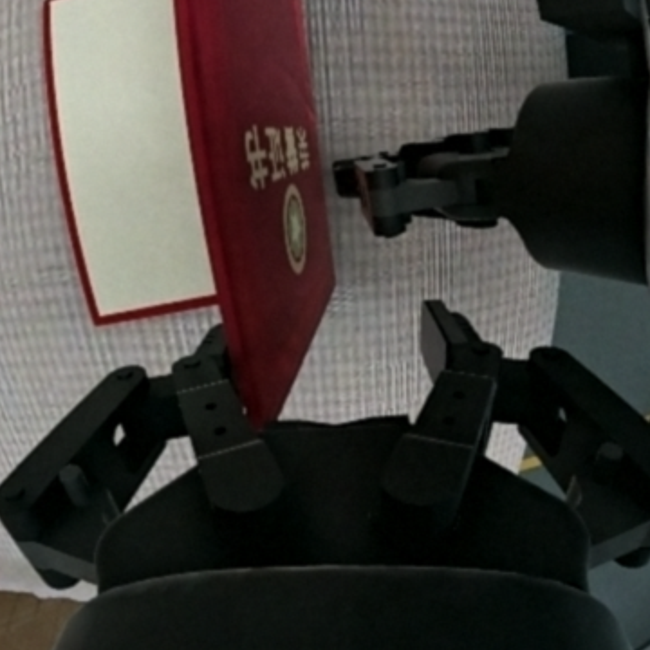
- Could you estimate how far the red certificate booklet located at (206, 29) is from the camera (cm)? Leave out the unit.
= 9.7
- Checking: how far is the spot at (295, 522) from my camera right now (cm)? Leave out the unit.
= 6.5
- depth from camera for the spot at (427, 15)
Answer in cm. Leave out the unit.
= 22.9
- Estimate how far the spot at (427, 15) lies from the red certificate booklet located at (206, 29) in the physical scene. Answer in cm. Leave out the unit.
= 20.4
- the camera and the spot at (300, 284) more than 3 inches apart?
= Yes
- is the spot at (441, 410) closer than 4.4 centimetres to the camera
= No
